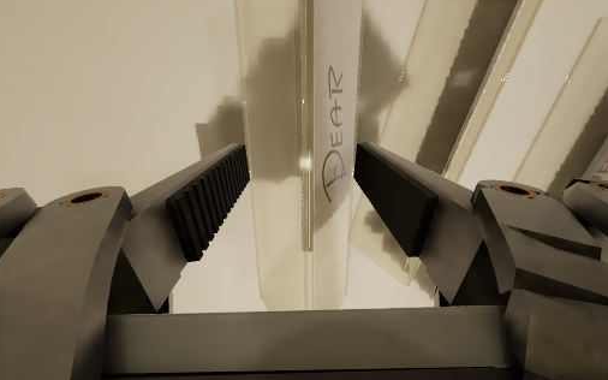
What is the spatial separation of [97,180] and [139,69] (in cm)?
9.0

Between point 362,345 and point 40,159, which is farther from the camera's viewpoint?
point 40,159

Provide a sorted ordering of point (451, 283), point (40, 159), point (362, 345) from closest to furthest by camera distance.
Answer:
point (362, 345) < point (451, 283) < point (40, 159)

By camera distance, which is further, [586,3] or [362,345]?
[586,3]

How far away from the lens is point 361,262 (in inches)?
6.92

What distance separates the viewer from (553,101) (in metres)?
0.14

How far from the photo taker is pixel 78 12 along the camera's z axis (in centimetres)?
11.5

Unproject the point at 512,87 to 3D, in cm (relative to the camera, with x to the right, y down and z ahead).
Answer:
(15.2, -7.5, 13.7)

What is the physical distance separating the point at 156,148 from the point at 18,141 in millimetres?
94

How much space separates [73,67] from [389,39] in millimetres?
208

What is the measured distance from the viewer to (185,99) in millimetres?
131

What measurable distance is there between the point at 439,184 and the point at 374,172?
0.099 feet

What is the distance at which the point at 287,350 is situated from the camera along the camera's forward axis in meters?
0.02

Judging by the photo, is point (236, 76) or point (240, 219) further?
point (240, 219)

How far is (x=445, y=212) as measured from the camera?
0.04 metres

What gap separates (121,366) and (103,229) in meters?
0.02

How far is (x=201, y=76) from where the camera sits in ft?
0.42

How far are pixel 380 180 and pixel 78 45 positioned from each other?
0.20 metres

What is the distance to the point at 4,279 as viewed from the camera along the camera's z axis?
0.02 m

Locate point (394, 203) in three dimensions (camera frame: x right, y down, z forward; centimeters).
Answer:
(3.0, 0.4, 6.1)

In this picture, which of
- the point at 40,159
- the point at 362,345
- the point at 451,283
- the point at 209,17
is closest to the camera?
the point at 362,345

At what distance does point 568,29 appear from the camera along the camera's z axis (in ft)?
0.42

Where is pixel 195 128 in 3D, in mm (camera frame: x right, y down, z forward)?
(-78, -45, 137)
